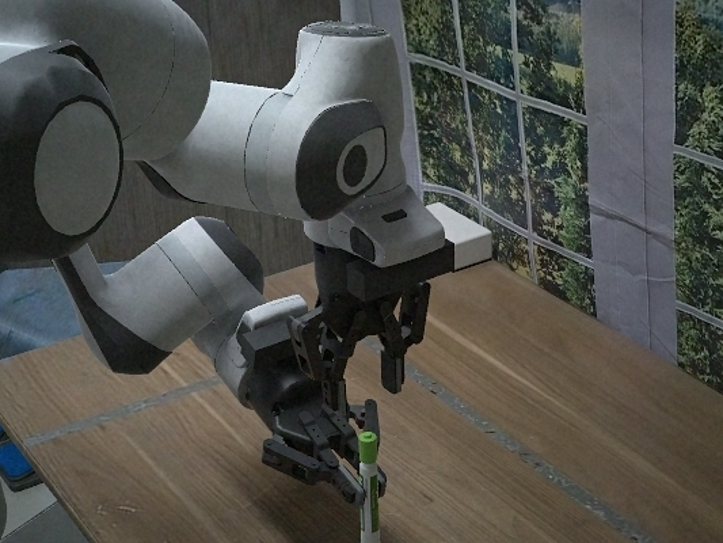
In camera coordinates, the green marker cap at <366, 452> has a depth of 1.32 meters.
In camera coordinates, the spot at pixel <513, 536> has a depth of 1.50 meters.
In camera coordinates, the spot at pixel <708, 151> has a depth of 1.62 meters.
In camera coordinates, the spot at pixel <76, 259> has a depth of 1.36 meters.
